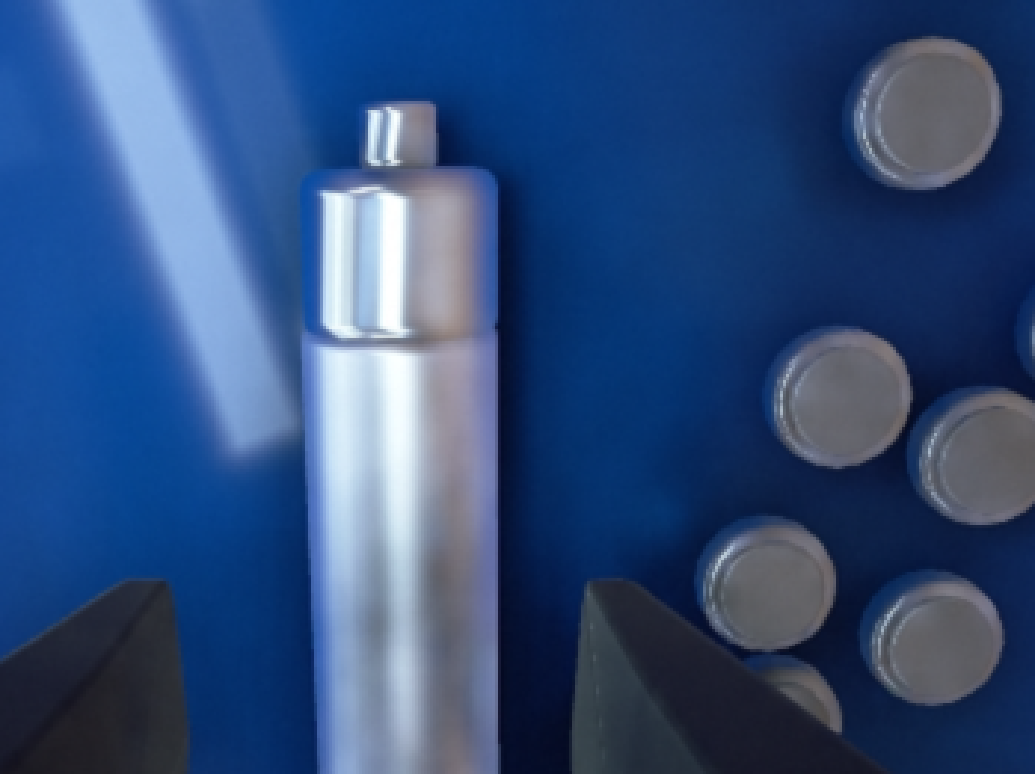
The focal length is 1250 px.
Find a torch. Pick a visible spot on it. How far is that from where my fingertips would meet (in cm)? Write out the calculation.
Where the fingertips would meet: at (379, 663), depth ≈ 7.7 cm
Torch: at (425, 517), depth ≈ 7.7 cm
Forward = object depth - fingertip depth = 7.7 - 7.7 = 0.0 cm
Right of the fingertips ≈ 0.3 cm
Down from the fingertips ≈ -0.9 cm
Straight-line distance = sqrt(forward^2 + right^2 + down^2) = sqrt(0.0^2 + 0.3^2 + (-0.9)^2) = 0.9 cm
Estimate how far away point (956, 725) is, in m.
0.094
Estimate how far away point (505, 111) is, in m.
0.083
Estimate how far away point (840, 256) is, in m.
0.086
